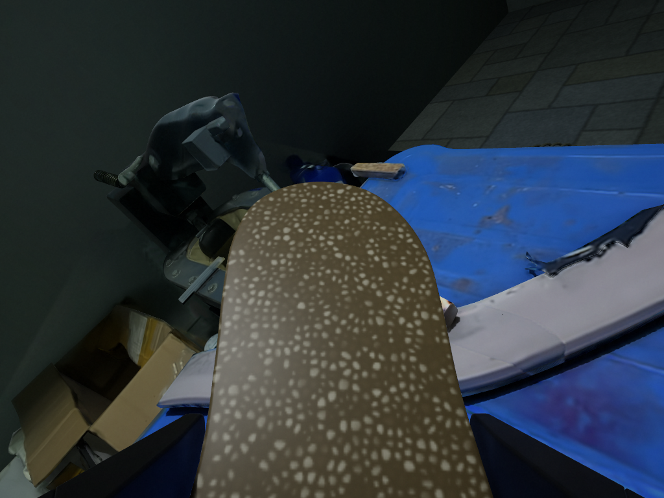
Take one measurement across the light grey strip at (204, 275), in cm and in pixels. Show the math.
True size ≈ 9.4 cm
Edges: (180, 302), (221, 257)
Size in pixels = √((221 − 180)² + (302 − 257)²) = 61 px
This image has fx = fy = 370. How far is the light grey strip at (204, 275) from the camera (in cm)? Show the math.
Depth = focal length × true size / size in pixels = 370 × 9.4 / 61 = 57.0 cm
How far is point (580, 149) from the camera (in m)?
0.26
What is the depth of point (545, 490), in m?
0.06
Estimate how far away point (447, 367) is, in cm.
9.6
